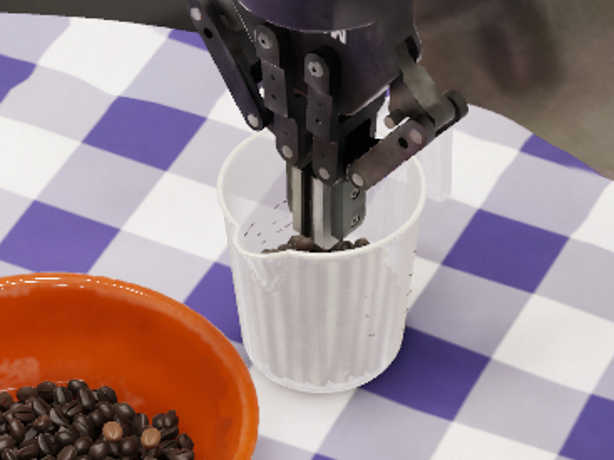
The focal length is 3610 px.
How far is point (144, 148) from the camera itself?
158.2 centimetres

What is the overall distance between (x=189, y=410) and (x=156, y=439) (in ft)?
0.073

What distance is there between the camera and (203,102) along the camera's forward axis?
160.5 cm

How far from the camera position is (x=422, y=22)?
282.0cm

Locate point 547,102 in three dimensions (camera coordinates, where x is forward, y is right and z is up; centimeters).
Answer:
(274.8, 18.3, 9.7)

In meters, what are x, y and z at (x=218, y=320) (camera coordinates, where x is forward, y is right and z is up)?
(1.499, -0.037, -0.037)

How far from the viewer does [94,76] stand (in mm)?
1619

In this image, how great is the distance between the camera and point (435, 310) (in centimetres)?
150.4

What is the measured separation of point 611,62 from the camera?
2.784 meters

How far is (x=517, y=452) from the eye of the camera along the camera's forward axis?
1442 millimetres

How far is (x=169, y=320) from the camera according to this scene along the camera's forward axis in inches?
55.99

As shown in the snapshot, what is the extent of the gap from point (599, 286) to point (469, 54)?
1.286m

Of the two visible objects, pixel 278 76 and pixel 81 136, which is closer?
pixel 278 76

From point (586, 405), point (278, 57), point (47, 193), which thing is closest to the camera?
point (278, 57)

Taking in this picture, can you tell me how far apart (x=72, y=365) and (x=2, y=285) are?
4.4cm

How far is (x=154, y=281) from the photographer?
59.72 inches

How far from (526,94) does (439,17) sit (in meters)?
0.113

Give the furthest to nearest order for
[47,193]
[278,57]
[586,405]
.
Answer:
[47,193] → [586,405] → [278,57]

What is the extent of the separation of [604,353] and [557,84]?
1.292 m

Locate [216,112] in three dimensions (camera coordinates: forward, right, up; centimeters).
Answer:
(160.0, -4.0, 5.2)

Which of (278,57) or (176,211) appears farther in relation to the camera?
(176,211)

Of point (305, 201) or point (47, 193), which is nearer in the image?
point (305, 201)

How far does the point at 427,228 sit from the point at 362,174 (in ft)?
0.526
